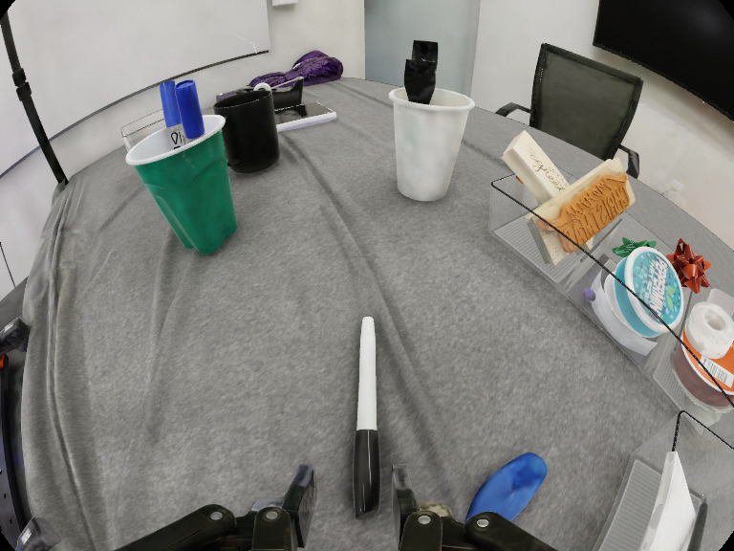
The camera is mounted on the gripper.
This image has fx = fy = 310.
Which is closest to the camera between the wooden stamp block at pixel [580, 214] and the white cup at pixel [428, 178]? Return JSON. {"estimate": "wooden stamp block"}
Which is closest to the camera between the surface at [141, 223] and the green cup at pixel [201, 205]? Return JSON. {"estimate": "green cup at pixel [201, 205]"}
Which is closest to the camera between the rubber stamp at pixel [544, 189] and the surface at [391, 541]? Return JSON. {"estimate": "surface at [391, 541]"}
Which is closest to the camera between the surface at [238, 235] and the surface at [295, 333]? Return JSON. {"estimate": "surface at [295, 333]"}
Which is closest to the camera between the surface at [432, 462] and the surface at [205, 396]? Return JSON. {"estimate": "surface at [432, 462]"}
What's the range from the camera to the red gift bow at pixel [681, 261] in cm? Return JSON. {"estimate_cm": 17.8}
